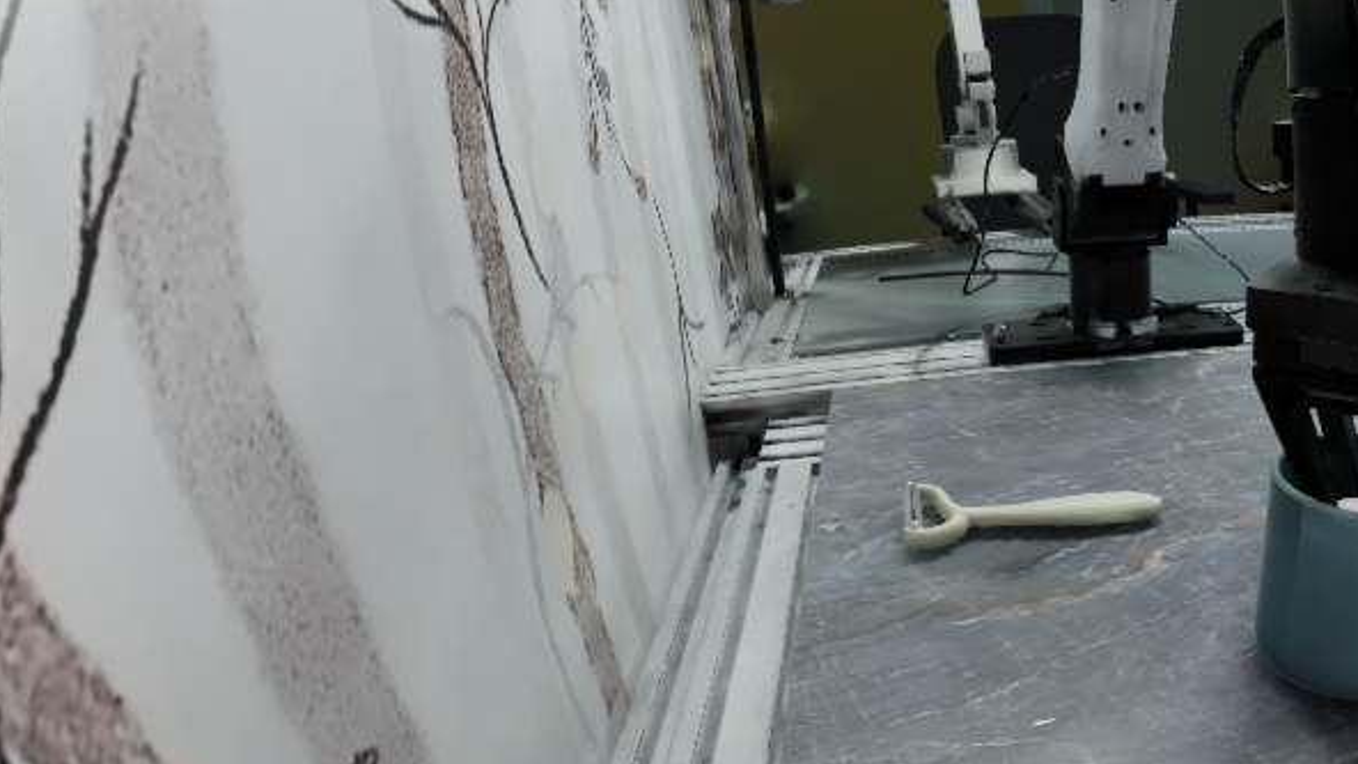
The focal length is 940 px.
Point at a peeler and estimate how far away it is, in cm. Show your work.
Location: (948, 533)
Edge pixels: (903, 514), (1109, 523)
Size in pixels = sqrt((1109 - 903)^2 + (523 - 514)^2) = 206 px
Actual size: about 10.0 cm
Depth = focal length * actual size / size in pixels = 940 * 10.0 / 206 = 45.6 cm
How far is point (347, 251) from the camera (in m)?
0.238
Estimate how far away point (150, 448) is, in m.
0.158
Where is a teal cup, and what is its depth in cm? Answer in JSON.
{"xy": [1317, 602], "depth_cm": 28.3}
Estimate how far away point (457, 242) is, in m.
0.313
